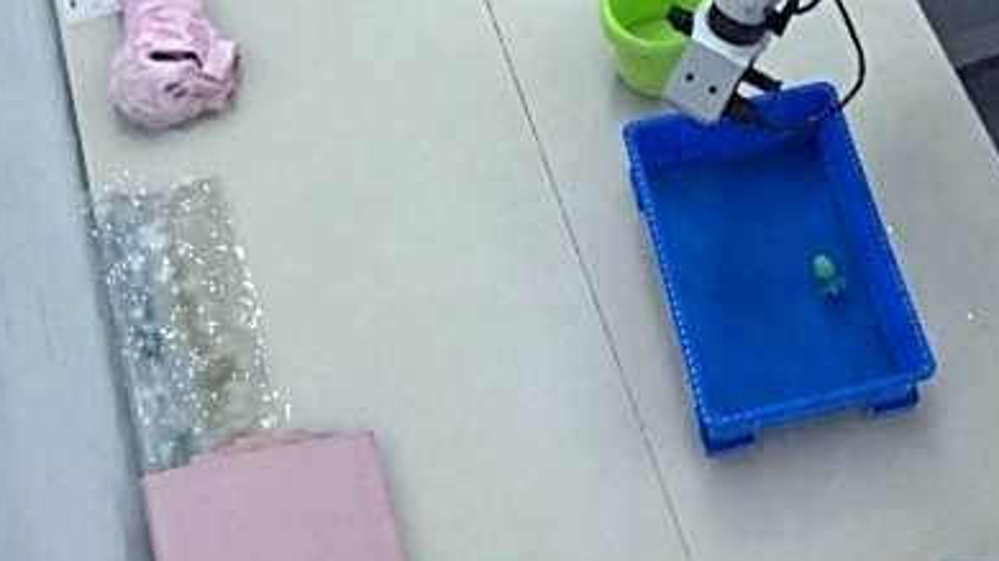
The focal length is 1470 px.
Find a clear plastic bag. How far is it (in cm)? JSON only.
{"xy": [193, 265], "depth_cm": 130.9}
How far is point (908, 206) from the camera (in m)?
1.347
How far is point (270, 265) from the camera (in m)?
1.333
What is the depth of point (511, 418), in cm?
125.8
